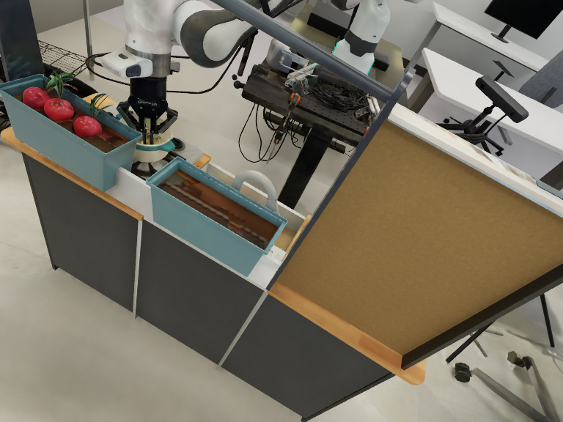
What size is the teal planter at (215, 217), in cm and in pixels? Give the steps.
True size ≈ 26.5 cm
Opposite edges: (148, 177), (270, 250)
Size in the image = √((270 - 148)² + (250 - 177)²) = 142 px
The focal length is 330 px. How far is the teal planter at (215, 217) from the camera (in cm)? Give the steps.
Depth = focal length · true size / size in the image = 330 · 26.5 / 142 = 61.6 cm
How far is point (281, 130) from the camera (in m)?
1.046
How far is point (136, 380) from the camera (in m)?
1.038
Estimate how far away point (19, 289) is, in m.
1.091
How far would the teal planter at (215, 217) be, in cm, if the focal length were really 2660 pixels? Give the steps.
Depth = focal length · true size / size in the image = 2660 · 26.5 / 142 = 496.4 cm
